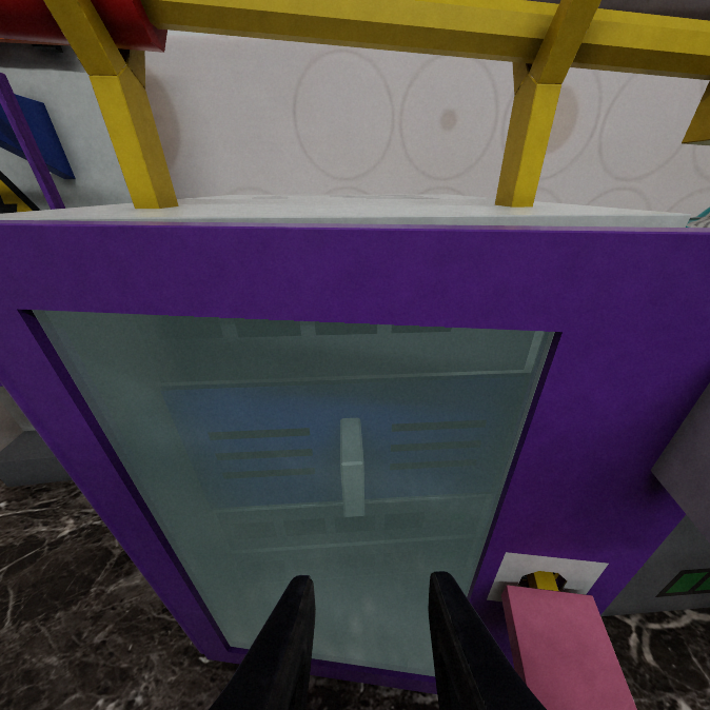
(1) am i left of point (x=39, y=551)
Solution: no
(2) You're looking through the wrist camera. How would you move to aim straight at point (x=124, y=4)? [millimeters]
Solution: left 63 millimeters; up 145 millimeters
(3) fingertips—point (x=127, y=101) distance? [millimeters]
Solution: 159 millimeters
